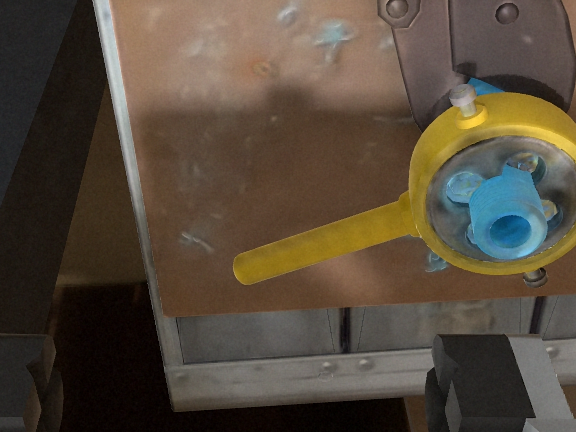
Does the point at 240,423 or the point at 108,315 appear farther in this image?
the point at 108,315

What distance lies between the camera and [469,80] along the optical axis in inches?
11.72

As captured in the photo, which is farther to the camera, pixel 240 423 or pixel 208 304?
pixel 240 423

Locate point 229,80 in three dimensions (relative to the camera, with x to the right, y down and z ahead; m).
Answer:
(-0.023, -0.054, 0.324)

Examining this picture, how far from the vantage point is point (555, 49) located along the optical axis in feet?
0.934

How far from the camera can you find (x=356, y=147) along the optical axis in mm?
346

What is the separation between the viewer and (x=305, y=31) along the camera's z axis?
313mm

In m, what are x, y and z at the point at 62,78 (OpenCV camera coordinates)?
(-0.210, -0.128, 0.754)

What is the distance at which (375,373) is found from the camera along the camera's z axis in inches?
17.09

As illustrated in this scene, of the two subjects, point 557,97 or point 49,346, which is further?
point 557,97

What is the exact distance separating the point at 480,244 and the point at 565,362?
0.219m

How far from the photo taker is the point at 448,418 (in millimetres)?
113

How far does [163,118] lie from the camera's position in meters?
0.332

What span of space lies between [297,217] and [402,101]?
0.071m

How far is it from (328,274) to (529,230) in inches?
6.02

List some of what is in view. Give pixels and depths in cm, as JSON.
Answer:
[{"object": "pipe threading die", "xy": [442, 225], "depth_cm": 26.4}, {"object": "blue pipe fitting", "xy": [497, 229], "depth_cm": 25.6}]

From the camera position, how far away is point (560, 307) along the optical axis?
0.415 meters

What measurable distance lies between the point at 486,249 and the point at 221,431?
94.0cm
